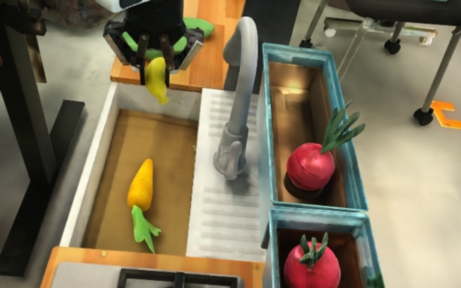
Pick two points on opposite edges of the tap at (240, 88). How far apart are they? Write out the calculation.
Real size ≈ 15.3 cm
Endpoints: (240, 18), (240, 135)
Size in the image = 135 - 18 = 117 px
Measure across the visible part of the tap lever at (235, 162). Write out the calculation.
Real size ≈ 3.3 cm
Endpoints: (225, 153), (243, 169)
Size in the image = √((243 - 225)² + (169 - 153)²) = 24 px
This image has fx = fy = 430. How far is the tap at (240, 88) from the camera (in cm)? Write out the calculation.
Depth = focal length · real size / size in the image = 430 · 15.3 / 117 = 56.2 cm
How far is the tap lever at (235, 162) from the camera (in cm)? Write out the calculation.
Depth = focal length · real size / size in the image = 430 · 3.3 / 24 = 59.1 cm
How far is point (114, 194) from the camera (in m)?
0.69
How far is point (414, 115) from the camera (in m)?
1.66
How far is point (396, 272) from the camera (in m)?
1.22
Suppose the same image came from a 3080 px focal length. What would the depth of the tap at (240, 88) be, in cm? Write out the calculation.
Depth = focal length · real size / size in the image = 3080 · 15.3 / 117 = 402.8 cm
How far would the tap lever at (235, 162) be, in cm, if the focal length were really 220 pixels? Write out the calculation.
Depth = focal length · real size / size in the image = 220 · 3.3 / 24 = 30.2 cm
